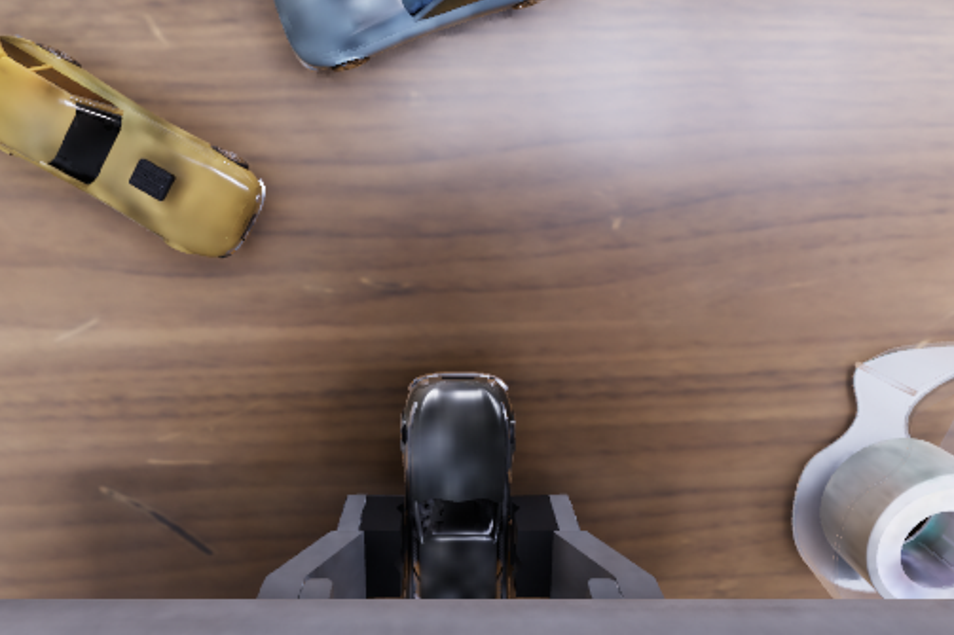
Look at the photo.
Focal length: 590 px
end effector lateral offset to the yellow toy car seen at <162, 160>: Left by 7cm.
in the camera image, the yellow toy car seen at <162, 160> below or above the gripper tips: Above.
